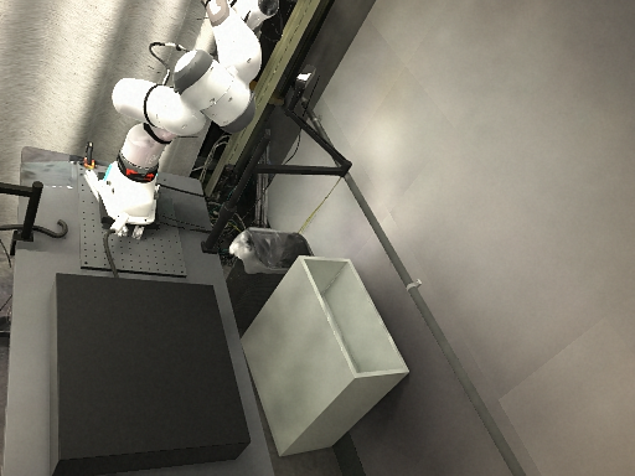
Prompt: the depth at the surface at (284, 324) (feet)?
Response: Roughly 8.2 ft.

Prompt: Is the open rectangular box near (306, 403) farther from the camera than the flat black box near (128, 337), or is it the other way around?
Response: The open rectangular box.

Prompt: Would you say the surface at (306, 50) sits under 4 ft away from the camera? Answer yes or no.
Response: No.

